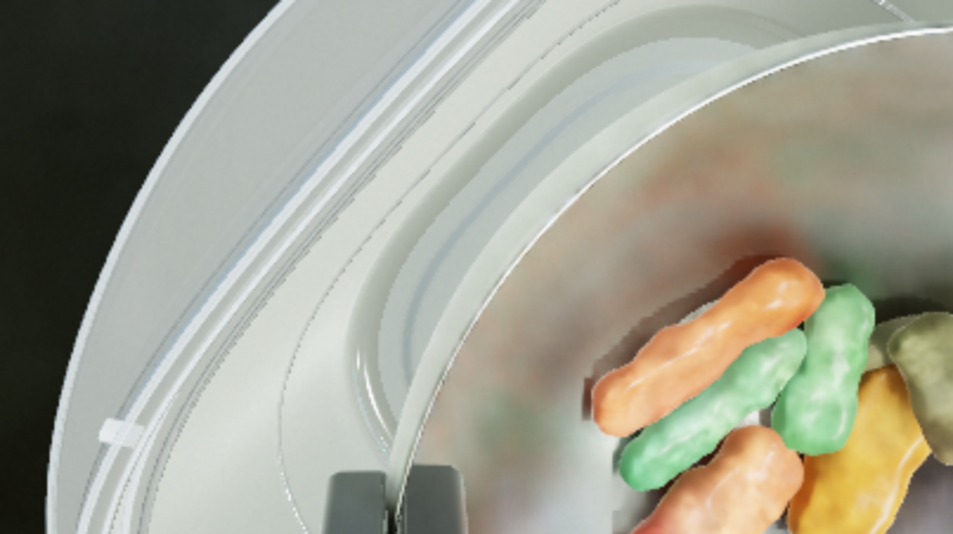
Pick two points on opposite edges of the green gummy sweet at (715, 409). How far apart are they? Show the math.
Real size ~ 3.3 cm
Edge pixels: (625, 481), (806, 338)
Apparent size = sqrt((806 - 625)**2 + (481 - 338)**2) = 231 px
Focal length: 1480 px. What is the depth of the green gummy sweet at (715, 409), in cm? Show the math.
Distance from the camera = focal length * real size / apparent size = 1480 * 3.3 / 231 = 21.1 cm
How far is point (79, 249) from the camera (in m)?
0.25
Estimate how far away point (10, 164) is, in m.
0.25
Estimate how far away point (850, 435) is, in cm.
21.6
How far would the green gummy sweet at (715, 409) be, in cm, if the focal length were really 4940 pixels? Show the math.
Distance from the camera = focal length * real size / apparent size = 4940 * 3.3 / 231 = 70.6 cm
